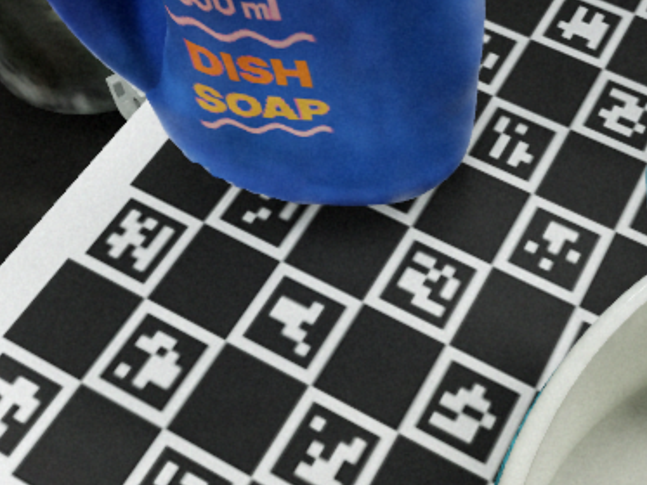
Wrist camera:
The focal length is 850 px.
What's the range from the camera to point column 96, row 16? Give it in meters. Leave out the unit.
0.153
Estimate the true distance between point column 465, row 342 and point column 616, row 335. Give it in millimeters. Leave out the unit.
66
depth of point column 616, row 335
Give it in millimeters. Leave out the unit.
108
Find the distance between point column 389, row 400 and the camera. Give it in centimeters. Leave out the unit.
16.9
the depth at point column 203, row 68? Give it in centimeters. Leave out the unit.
15.3
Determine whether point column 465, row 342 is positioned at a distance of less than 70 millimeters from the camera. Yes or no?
No
